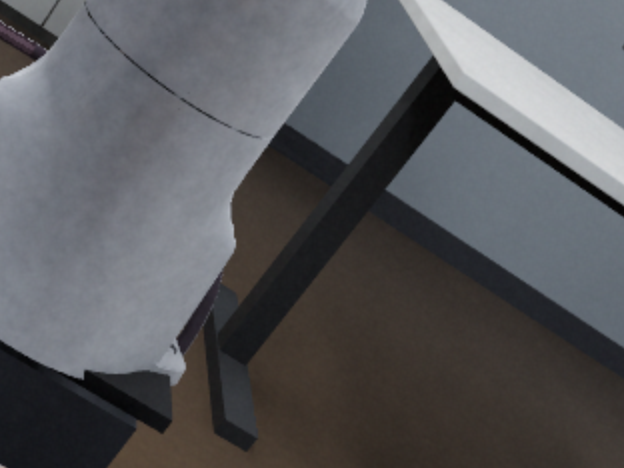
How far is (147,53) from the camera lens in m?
0.696

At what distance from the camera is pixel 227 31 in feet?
2.261

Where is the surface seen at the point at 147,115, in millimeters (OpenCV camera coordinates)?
(-74, -53, 701)

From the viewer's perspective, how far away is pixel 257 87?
2.316 ft

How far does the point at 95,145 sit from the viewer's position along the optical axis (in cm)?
70.6

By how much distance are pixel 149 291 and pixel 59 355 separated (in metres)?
0.053

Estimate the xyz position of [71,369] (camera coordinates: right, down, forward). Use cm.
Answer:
(-11.4, 6.4, 73.3)

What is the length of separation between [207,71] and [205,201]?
68 mm

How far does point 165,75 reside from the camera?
696 mm

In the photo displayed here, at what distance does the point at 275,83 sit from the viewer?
2.329 ft

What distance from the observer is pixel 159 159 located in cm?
70.8

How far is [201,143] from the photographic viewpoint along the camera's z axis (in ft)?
2.330

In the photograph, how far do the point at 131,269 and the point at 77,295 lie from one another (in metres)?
0.028

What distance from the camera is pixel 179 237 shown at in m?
0.737

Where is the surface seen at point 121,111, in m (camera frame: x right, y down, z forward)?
(-0.086, -0.055, 0.702)
